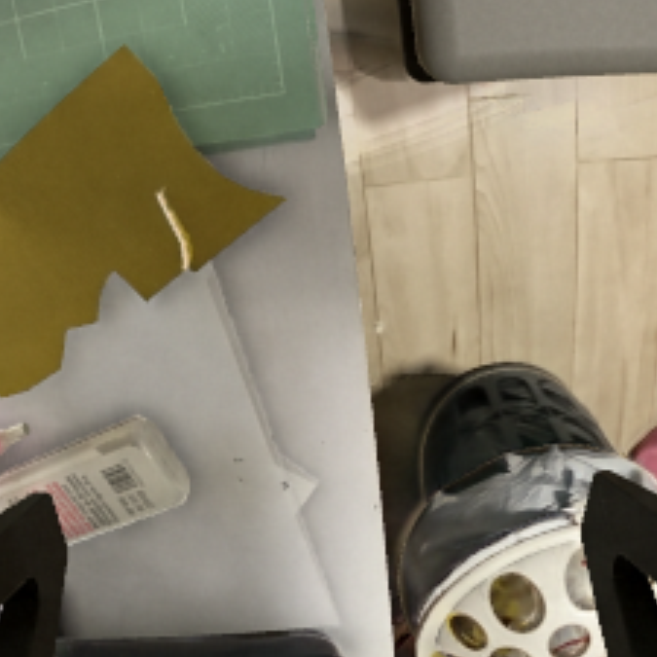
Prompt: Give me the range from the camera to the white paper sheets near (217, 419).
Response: approx. 0.262 m

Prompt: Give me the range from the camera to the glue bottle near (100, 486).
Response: approx. 0.254 m

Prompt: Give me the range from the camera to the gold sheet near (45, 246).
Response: approx. 0.227 m

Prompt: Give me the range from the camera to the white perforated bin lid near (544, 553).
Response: approx. 0.733 m

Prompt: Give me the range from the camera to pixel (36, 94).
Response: approx. 0.205 m

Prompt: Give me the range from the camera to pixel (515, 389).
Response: approx. 1.042 m

